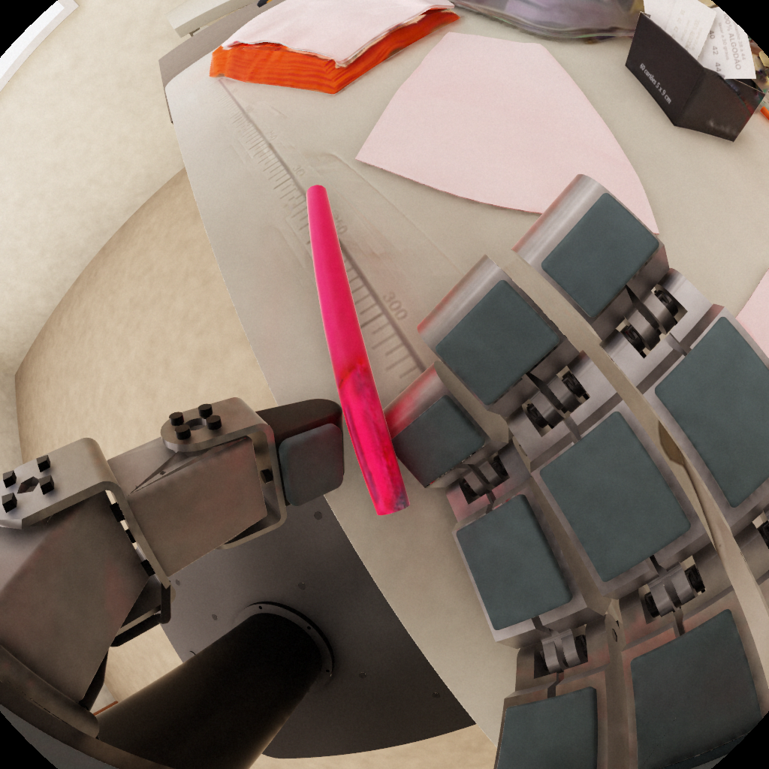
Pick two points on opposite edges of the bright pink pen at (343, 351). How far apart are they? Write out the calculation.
Physical span ≈ 1.0 cm
Endpoints: (329, 355), (364, 346)
Apparent span = √((364 − 329)² + (355 − 346)²) = 36 px
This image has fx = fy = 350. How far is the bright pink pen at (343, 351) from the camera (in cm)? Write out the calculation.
Depth = focal length × physical span ÷ apparent span = 350 × 1.0 ÷ 36 = 9.7 cm
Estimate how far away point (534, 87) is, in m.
0.140
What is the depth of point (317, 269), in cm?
10.6
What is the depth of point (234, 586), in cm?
49.1
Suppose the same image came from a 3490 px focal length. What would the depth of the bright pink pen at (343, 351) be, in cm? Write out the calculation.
Depth = focal length × physical span ÷ apparent span = 3490 × 1.0 ÷ 36 = 96.9 cm
